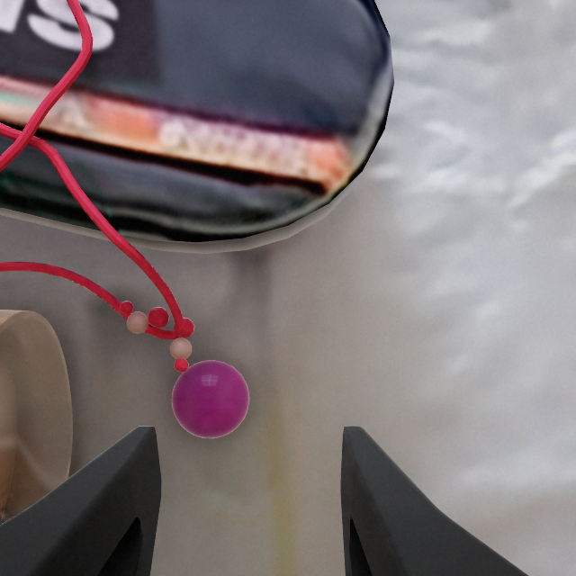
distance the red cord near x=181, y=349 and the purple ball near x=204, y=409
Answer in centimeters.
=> 2.2
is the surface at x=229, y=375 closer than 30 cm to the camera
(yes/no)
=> yes
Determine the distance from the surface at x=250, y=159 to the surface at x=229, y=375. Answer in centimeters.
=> 5.7
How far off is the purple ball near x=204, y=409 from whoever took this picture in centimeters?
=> 15.4
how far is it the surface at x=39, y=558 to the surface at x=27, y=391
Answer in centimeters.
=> 11.7
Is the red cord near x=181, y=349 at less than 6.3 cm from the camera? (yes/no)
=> no
